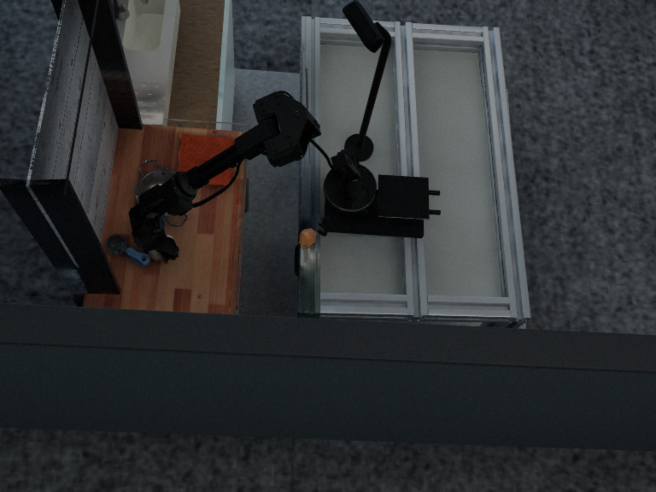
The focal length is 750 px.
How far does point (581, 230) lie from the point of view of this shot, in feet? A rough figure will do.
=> approximately 7 feet
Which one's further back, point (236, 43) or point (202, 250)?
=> point (236, 43)
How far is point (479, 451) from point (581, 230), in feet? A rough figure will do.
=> approximately 2 feet
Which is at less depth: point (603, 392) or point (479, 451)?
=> point (603, 392)
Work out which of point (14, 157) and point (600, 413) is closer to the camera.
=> point (600, 413)
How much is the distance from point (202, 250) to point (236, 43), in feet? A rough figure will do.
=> approximately 3 feet
